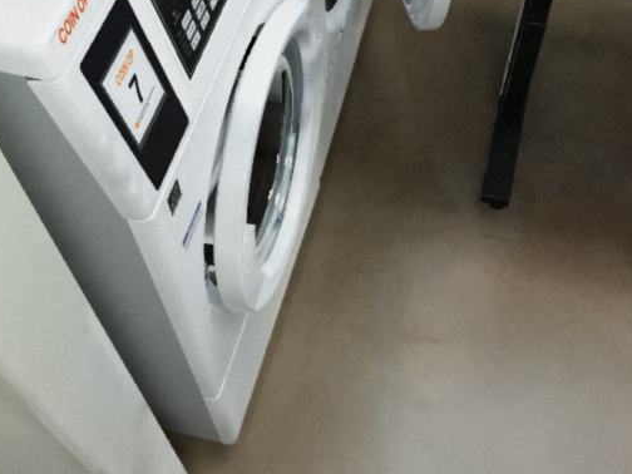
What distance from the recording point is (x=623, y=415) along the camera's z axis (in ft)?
5.54

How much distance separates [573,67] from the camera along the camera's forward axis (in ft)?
7.41

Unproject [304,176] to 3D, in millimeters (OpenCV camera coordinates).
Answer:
(-21, -116, 1559)

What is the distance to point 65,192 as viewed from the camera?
918 millimetres

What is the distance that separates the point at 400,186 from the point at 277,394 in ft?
2.10

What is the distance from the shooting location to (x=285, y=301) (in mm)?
1866

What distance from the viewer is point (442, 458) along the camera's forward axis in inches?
64.89

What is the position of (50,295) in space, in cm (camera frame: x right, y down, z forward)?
(-26.2, 6.0, 80.9)

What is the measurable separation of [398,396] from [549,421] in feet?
1.12

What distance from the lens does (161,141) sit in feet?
3.05

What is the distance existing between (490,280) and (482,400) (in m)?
0.31

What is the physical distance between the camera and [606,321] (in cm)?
181.5

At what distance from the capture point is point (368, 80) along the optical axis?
2.24 meters

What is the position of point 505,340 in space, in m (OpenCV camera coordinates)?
(0.442, 0.240, 1.796)

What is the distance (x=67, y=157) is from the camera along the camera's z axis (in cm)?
85.5
